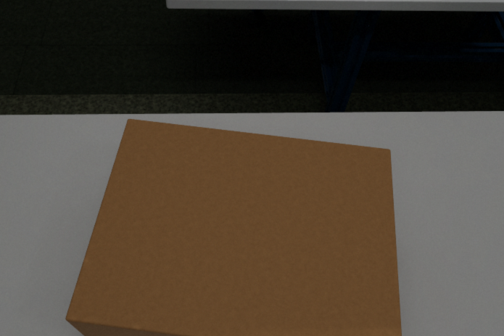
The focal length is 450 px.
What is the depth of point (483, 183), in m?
0.530
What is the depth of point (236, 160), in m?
0.429
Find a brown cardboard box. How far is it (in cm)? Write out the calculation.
Position in the image: (217, 284)
Edges: (93, 227), (397, 267)
Size in the image = √((397 - 93)² + (267 - 227)²) = 307 px
True size ≈ 25.9 cm
Depth = focal length × true size / size in the image = 450 × 25.9 / 307 = 38.0 cm
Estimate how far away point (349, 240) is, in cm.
39.0
